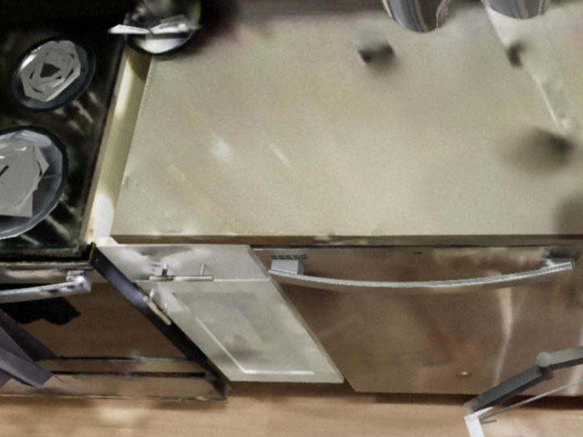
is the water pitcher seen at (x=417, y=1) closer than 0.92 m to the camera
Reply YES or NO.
NO

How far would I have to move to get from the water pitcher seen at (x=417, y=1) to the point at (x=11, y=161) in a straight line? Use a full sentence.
A string stretched from the water pitcher seen at (x=417, y=1) to the point at (x=11, y=161) would measure 0.86 m.

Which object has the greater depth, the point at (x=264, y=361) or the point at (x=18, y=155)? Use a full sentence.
Comparing the point at (x=264, y=361) with the point at (x=18, y=155), the object at greater depth is the point at (x=264, y=361).

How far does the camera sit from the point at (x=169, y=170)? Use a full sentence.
The camera is separated from the point at (x=169, y=170) by 2.15 m.

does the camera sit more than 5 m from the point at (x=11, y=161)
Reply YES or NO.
NO

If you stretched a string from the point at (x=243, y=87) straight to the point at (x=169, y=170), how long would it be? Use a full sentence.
The estimated distance from the point at (x=169, y=170) to the point at (x=243, y=87) is 0.22 m.

